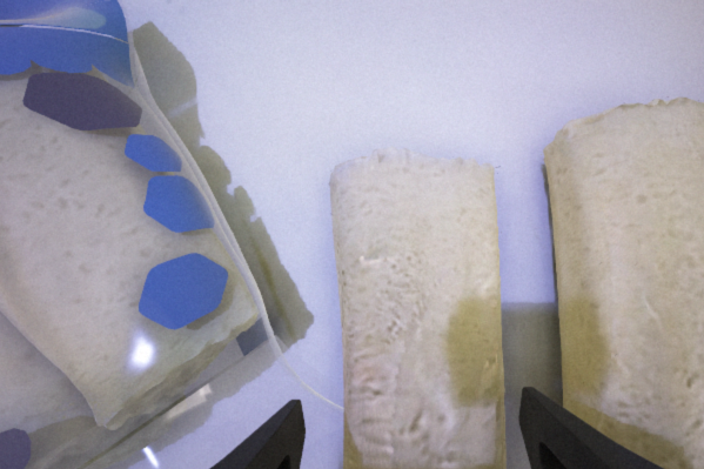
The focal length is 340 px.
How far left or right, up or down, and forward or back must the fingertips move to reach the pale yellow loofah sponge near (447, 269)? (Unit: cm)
The fingertips need to go 1 cm to the right, 4 cm up and 2 cm forward.
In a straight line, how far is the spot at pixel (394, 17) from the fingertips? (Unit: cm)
Approximately 18 cm.
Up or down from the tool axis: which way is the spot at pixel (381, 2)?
To aim directly at the spot at pixel (381, 2), the end effector must shift, in its own frame, up.
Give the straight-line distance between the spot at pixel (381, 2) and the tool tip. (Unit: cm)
Around 19 cm, I'd say.
